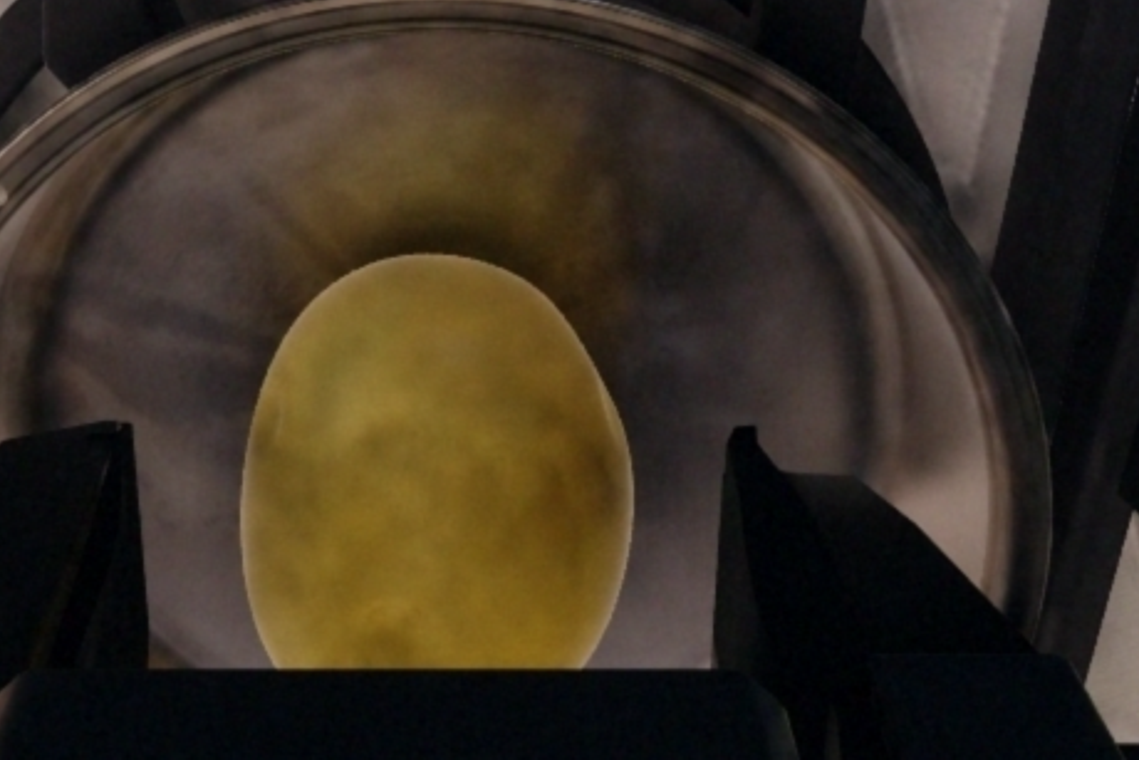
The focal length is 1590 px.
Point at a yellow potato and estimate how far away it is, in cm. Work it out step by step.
Position in the image: (506, 508)
Opposite edges: (245, 461), (630, 461)
Size in pixels = 630 - 245 = 385 px
Actual size ≈ 3.1 cm
Depth = focal length × actual size / size in pixels = 1590 × 3.1 / 385 = 12.8 cm
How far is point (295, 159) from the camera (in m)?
0.148
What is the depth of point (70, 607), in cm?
10.1
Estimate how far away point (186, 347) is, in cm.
15.4
